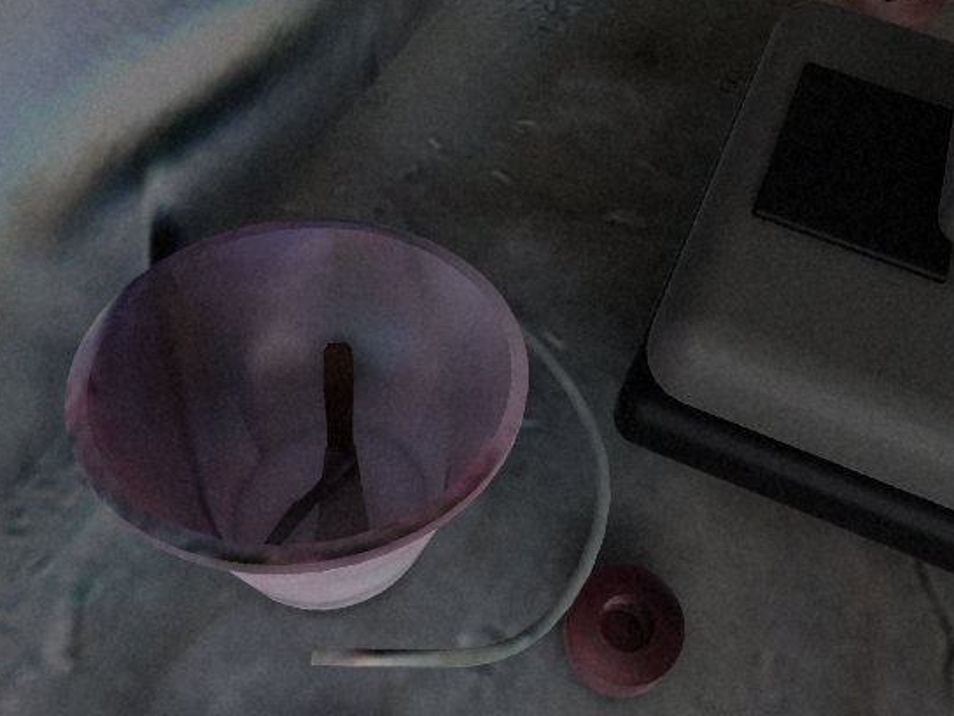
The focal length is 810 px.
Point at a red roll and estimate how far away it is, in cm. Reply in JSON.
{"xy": [617, 645], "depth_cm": 61.3}
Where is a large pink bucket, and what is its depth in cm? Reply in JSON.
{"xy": [193, 457], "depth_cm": 58.4}
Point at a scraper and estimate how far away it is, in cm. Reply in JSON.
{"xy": [322, 489], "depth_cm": 60.6}
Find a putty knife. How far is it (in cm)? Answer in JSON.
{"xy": [340, 410], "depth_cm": 62.3}
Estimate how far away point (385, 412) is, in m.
0.68
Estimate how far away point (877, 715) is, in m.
0.61
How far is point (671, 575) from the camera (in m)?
0.65
